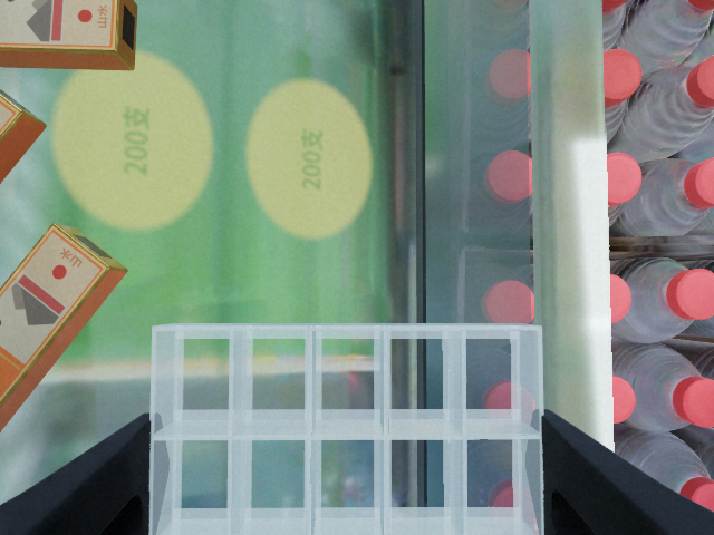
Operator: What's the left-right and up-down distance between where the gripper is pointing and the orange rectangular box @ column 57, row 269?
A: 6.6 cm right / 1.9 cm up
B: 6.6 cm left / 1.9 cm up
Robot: B
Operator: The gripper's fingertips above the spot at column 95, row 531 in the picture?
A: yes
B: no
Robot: A
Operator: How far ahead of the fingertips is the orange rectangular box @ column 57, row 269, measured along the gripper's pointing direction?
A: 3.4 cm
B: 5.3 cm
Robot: A
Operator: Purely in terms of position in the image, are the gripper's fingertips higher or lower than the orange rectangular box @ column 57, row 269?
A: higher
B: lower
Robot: B
